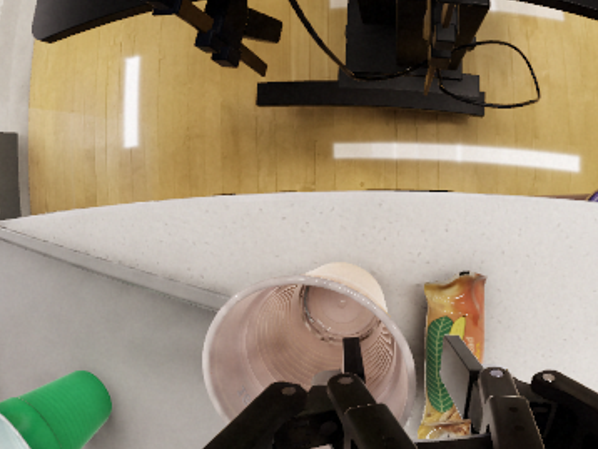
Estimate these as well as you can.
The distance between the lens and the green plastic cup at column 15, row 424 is 21.1 cm.
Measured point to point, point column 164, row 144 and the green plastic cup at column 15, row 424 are 112.2 cm apart.
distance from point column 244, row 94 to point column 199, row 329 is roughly 99.3 cm
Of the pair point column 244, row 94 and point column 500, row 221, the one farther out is point column 244, row 94.
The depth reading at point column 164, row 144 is 123.0 cm.
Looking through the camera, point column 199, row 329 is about 28.9 cm away.
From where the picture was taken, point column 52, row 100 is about 134.0 cm away.
